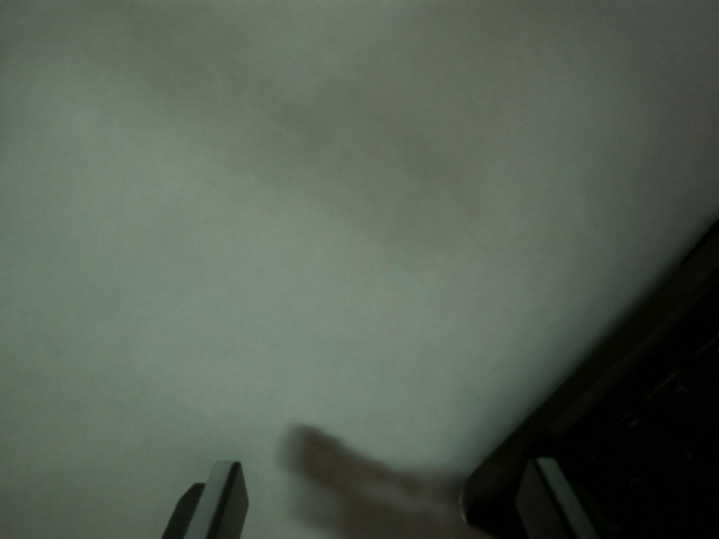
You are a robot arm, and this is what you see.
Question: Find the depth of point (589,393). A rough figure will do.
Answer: About 4 inches.

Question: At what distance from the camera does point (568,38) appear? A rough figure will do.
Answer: About 4 inches.

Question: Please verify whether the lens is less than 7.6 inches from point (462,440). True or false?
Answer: True.

